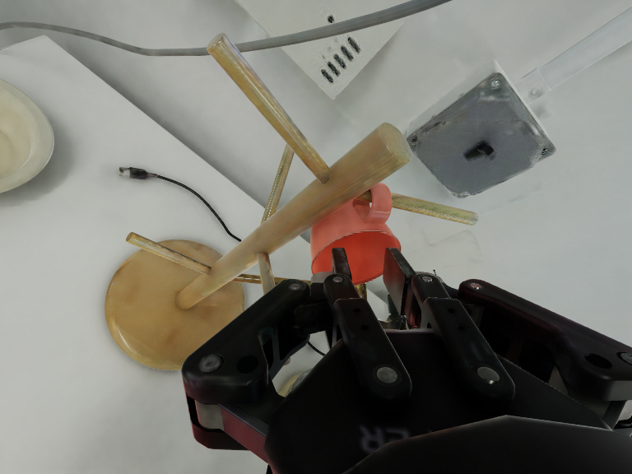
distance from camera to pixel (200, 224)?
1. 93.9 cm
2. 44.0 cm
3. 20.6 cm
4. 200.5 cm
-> 2
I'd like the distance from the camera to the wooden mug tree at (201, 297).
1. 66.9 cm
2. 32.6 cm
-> 2
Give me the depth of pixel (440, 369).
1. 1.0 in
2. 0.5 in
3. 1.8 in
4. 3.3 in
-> 4
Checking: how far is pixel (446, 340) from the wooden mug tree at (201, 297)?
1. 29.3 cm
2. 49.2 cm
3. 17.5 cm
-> 1
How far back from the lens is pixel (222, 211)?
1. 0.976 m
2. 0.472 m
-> 2
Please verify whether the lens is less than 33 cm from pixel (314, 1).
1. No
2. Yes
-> 2
